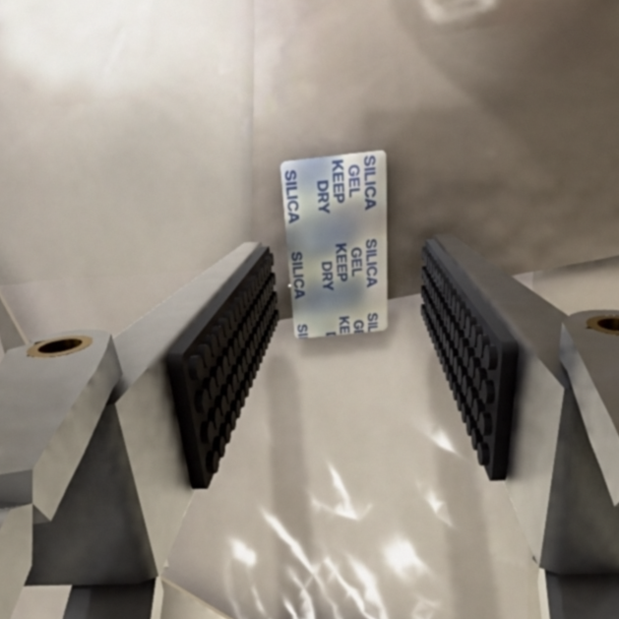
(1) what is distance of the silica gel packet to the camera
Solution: 13.4 cm
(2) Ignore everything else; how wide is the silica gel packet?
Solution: 2.5 cm
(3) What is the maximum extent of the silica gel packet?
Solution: 4.5 cm
